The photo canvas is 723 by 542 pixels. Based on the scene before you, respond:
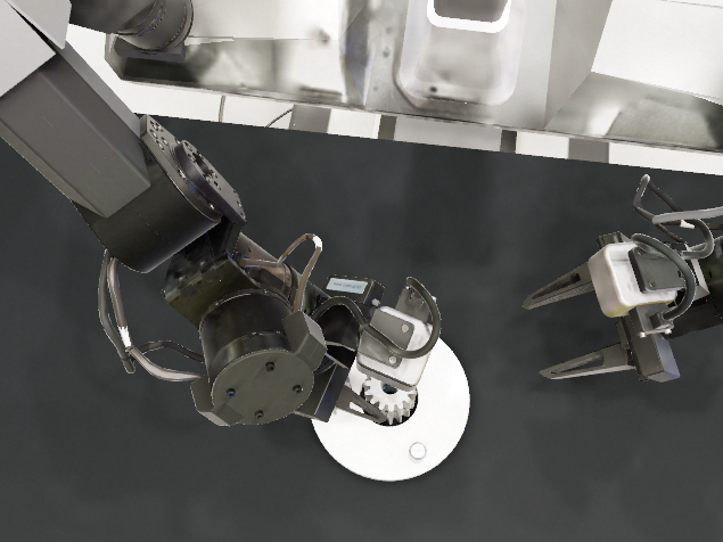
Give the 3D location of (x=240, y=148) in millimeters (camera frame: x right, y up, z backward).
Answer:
(-120, 122, -720)

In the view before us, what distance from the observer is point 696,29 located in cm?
73.2

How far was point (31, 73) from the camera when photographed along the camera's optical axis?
1.112ft

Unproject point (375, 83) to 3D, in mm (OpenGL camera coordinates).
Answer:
(15, 209, -804)

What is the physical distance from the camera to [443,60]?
0.762 meters

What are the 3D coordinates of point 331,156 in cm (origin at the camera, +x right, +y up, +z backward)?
(-2.9, 11.3, -71.3)

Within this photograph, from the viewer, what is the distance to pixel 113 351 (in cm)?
64.8

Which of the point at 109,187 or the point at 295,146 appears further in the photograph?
the point at 295,146

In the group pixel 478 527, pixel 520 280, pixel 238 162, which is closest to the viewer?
pixel 478 527

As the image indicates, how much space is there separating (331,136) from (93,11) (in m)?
0.241

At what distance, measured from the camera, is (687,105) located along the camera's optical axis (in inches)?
29.48

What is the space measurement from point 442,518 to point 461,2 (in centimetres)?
44.4

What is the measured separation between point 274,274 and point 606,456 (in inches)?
13.04

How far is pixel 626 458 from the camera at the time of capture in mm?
597

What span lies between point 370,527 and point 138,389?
0.766 feet

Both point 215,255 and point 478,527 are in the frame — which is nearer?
point 215,255

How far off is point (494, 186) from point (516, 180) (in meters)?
0.022

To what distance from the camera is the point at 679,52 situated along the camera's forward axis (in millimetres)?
736

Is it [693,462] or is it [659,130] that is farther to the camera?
[659,130]

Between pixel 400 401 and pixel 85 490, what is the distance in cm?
27.6

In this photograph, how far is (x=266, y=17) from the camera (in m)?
0.773

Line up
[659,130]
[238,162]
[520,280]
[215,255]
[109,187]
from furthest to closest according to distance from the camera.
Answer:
[659,130] > [238,162] > [520,280] > [215,255] > [109,187]

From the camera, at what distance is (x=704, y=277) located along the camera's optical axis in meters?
0.481
